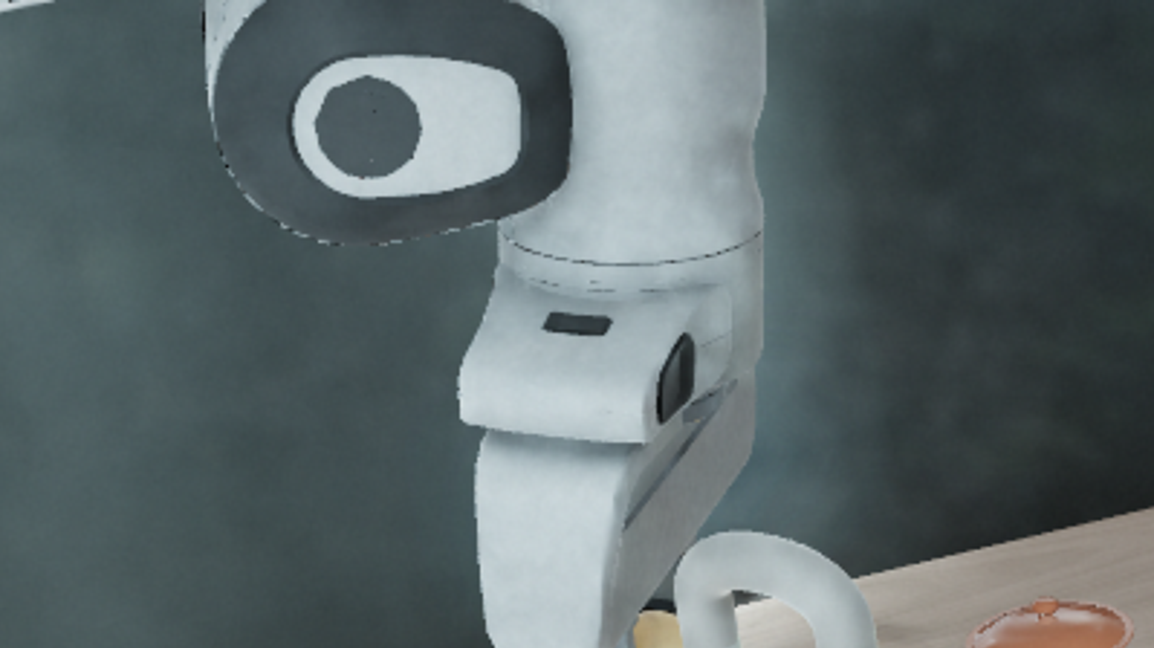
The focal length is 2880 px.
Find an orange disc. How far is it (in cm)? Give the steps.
Pixel: (1057, 637)
Edge pixels: (966, 636), (1133, 636)
Span in the image = 1133 - 966 = 167 px
True span ~ 8.2 cm
Depth = focal length * true span / span in the image = 2880 * 8.2 / 167 = 141.4 cm
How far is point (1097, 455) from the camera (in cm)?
151.4
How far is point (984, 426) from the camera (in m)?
1.498
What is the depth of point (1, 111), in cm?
136.0
